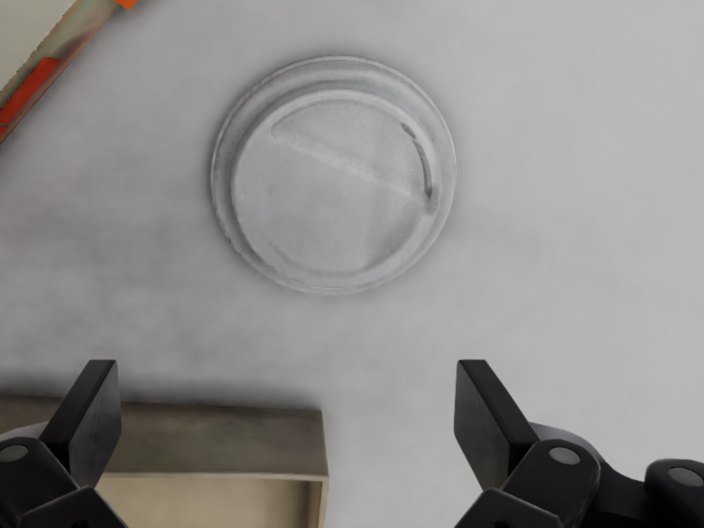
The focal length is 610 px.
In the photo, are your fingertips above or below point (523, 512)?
In the photo, the fingertips are above point (523, 512).

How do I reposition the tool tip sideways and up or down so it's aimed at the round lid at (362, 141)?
Jog 2.6 cm to the right and 5.8 cm up.

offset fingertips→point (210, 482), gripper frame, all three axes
I'd say 3.4 cm to the left, 9.7 cm down and 8.5 cm forward.

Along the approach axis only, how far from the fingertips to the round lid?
Still 5.8 cm.

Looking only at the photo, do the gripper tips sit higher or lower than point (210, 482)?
In the photo, the gripper tips appear higher than point (210, 482).

